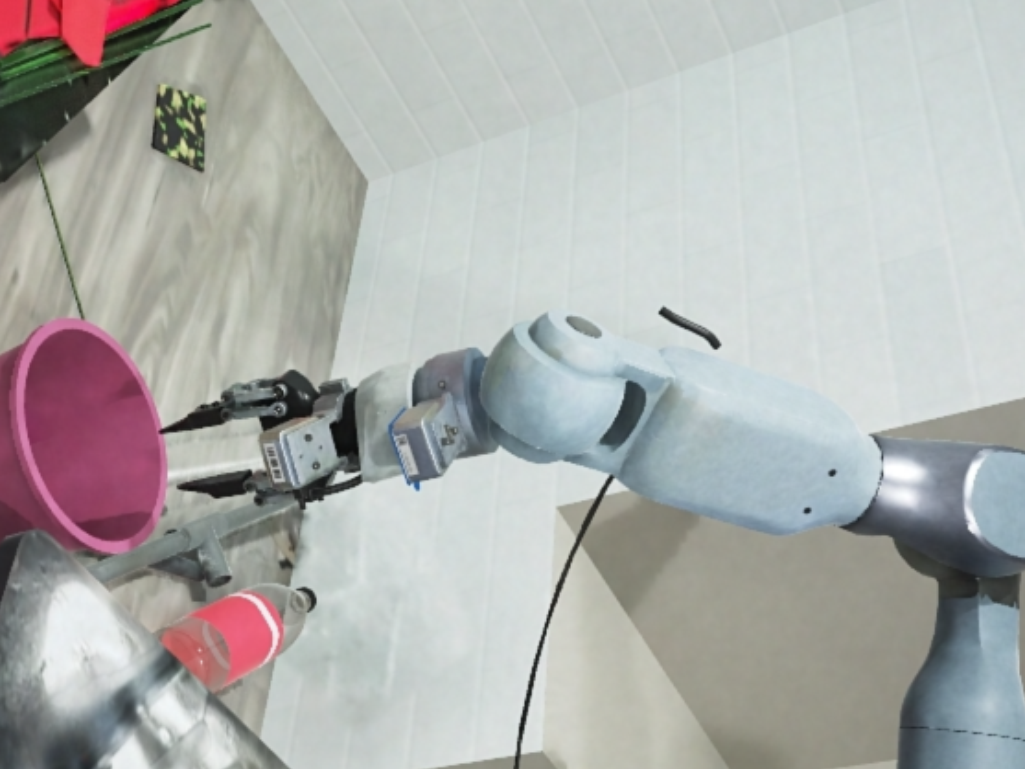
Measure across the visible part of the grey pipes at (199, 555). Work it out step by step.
Physical span ~ 7.4 cm
Edge pixels: (187, 522), (210, 586)
Span in the image = sqrt((210 - 187)**2 + (586 - 522)**2) = 68 px
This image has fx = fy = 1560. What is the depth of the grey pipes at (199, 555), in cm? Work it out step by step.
Depth = focal length * physical span / span in the image = 1560 * 7.4 / 68 = 169.8 cm
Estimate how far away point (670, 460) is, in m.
1.061
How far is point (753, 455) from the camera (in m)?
1.066
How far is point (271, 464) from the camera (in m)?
1.068
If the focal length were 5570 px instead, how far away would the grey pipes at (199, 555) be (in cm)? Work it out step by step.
Depth = focal length * physical span / span in the image = 5570 * 7.4 / 68 = 606.1 cm
